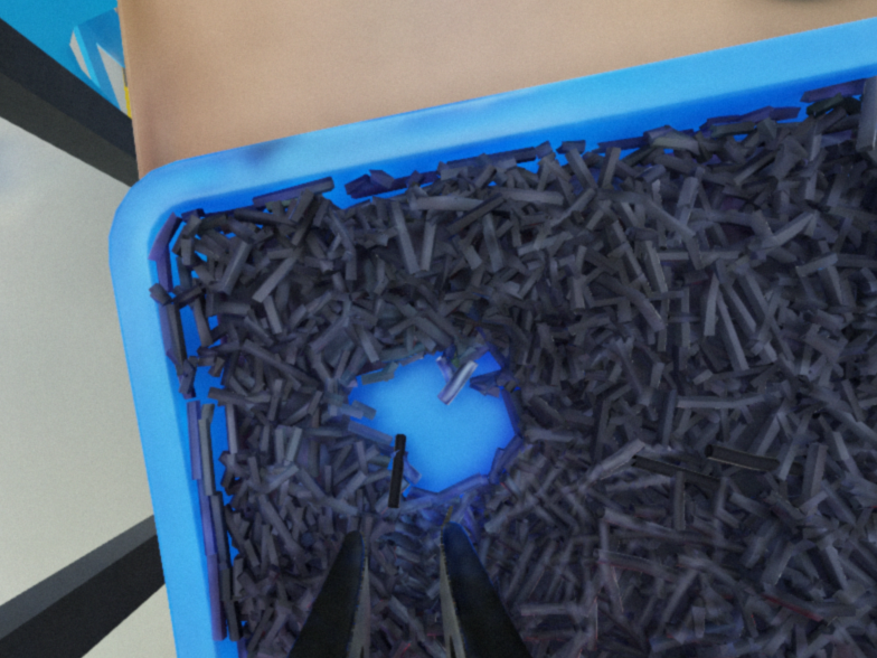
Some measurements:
What's the horizontal offset of point column 779, row 119 from the tool tip in this view? Use cm. No need to be exact. right: 8 cm
need the TCP aimed at point column 779, row 119, camera frame up or down? up
gap between jaw tips and point column 413, row 197? Use cm. No need to be exact. about 8 cm
From the jaws, how far left or right is point column 257, row 178? Use cm. No need to be exact. left: 3 cm
Please report the up or down distance, in the wrist camera image, between the gripper's pointing line and point column 257, row 178. Use cm. No need to be exact. up: 7 cm
How far must the end effector move forward until its tips are level with point column 779, row 119? Use cm. No need to be exact. about 5 cm
